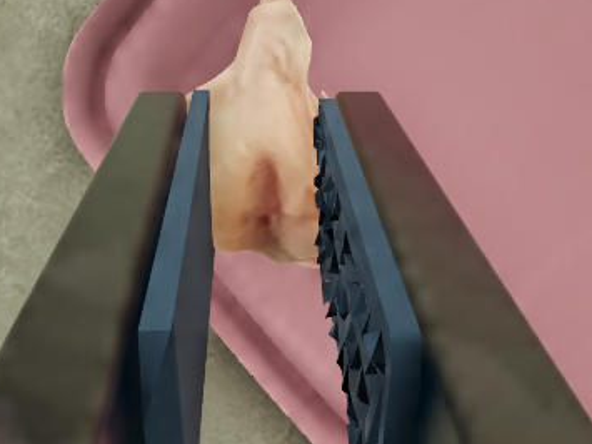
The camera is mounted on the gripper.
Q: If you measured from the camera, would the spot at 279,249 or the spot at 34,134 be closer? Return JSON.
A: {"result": "spot at 279,249"}
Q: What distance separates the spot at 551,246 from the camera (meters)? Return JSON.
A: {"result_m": 0.151}
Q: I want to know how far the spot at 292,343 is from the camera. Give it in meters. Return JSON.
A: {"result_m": 0.148}
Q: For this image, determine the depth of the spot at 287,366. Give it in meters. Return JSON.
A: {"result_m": 0.150}
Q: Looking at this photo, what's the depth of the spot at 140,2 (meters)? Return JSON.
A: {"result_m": 0.163}
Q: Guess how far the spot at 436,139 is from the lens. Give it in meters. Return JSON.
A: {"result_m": 0.158}
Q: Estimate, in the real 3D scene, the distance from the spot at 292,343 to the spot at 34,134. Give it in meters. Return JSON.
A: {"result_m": 0.087}
